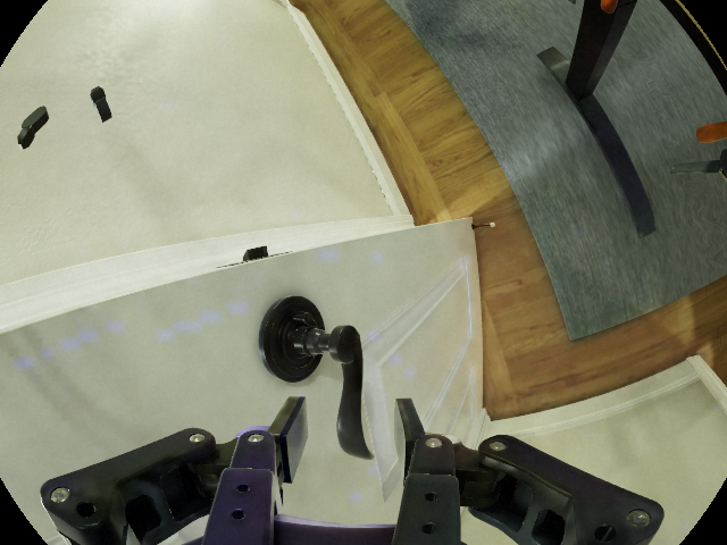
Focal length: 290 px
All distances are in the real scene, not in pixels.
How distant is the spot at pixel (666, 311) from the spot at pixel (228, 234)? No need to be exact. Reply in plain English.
The distance is about 1.35 m.

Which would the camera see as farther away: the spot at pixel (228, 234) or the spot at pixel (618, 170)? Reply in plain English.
The spot at pixel (618, 170), I'd say.

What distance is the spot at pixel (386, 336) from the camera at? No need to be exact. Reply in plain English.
Somewhere near 0.36 m.

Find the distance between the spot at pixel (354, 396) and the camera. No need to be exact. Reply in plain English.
I'd estimate 0.18 m.

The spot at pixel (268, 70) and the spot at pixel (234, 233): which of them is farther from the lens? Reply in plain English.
The spot at pixel (268, 70), I'd say.

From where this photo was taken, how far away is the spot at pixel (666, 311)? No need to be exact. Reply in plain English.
0.62 m, roughly.

